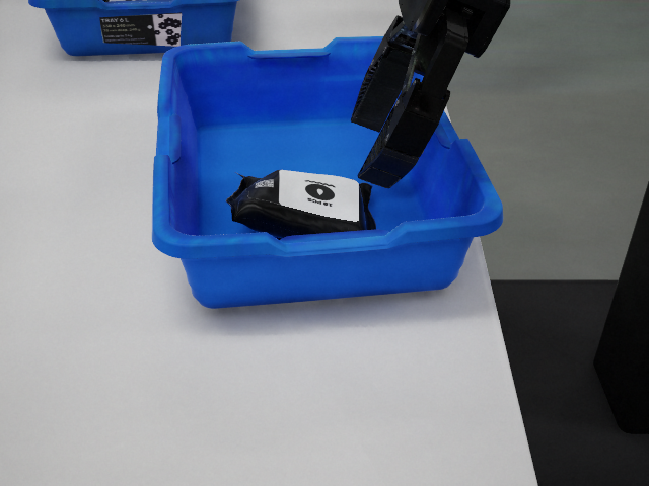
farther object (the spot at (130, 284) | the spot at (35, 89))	spot at (35, 89)
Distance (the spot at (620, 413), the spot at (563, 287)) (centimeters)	30
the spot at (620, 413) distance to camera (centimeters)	112
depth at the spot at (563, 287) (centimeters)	138
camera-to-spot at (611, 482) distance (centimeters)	105
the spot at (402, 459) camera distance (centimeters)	47
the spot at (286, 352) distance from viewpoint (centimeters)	54
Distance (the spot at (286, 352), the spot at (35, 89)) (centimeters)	48
